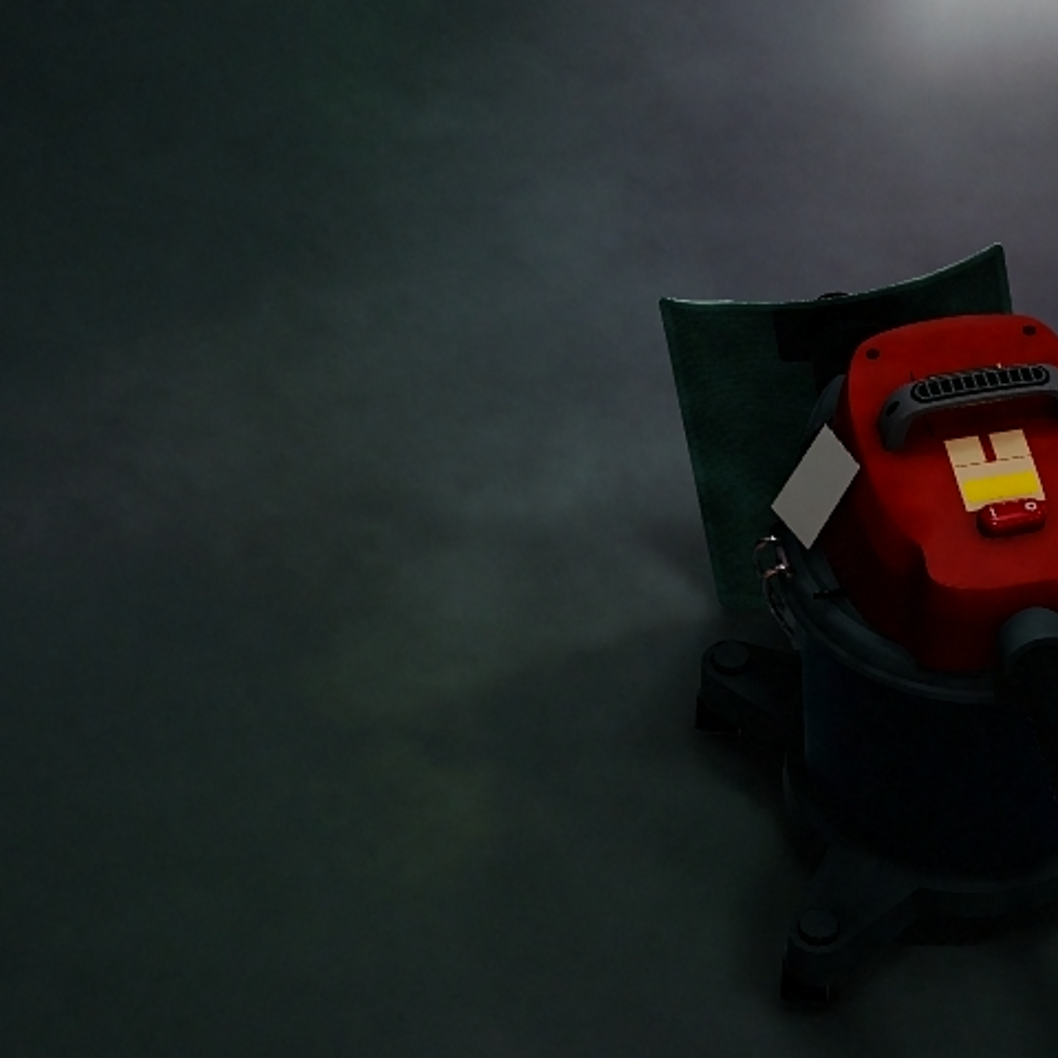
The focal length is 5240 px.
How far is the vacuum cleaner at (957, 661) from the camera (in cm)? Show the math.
Physical size ≈ 45.1 cm
Opposite edges: (898, 328), (1002, 914)
Apparent size = √((1002 − 898)² + (914 − 328)²) = 595 px
Distance from the camera = focal length × physical size / apparent size = 5240 × 45.1 / 595 = 397.2 cm
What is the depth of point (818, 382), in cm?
386.6
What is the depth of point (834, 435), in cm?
376.9
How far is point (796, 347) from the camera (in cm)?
393.9
